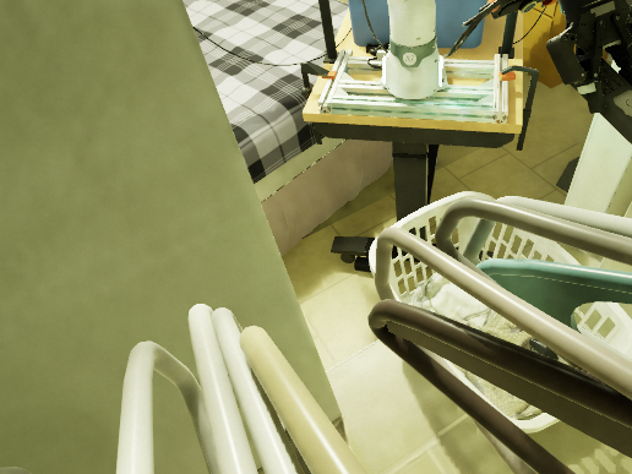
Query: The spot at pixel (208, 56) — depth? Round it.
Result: 1.9 m.
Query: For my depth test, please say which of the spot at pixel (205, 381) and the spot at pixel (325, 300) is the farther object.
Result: The spot at pixel (325, 300).
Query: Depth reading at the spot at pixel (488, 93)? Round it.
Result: 1.2 m.
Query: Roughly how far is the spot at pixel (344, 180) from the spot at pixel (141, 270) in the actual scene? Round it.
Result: 1.5 m.
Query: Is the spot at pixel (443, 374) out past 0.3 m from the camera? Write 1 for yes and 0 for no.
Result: 0
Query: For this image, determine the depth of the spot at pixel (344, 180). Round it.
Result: 2.0 m.
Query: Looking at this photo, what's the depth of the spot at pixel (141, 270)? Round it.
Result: 0.6 m.
